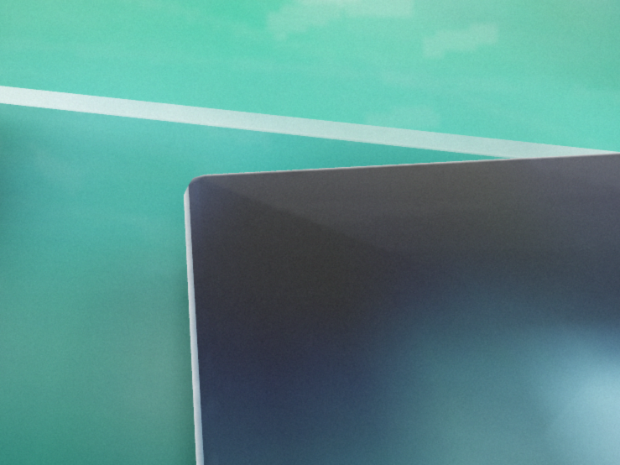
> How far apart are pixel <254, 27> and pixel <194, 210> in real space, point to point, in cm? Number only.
16.4
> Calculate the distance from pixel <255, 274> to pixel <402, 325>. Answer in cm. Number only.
3.1
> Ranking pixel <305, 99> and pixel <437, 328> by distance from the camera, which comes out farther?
pixel <305, 99>
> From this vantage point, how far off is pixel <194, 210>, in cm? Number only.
17.4
